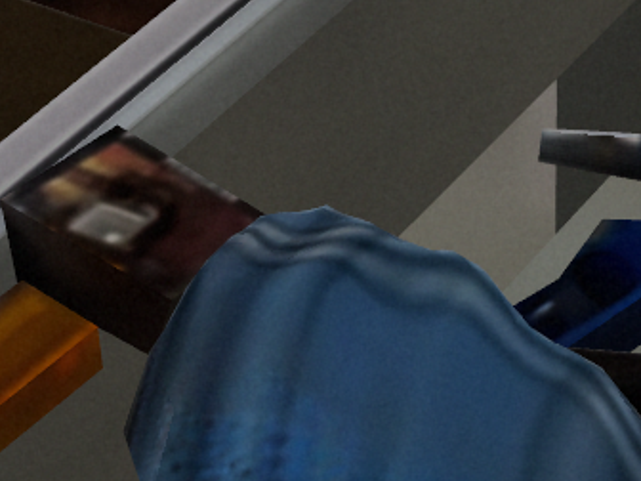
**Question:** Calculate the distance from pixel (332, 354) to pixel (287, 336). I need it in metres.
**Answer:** about 0.010 m

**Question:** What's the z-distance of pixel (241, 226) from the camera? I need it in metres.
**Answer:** about 0.618 m

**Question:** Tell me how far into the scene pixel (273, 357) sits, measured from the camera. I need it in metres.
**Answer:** about 0.535 m

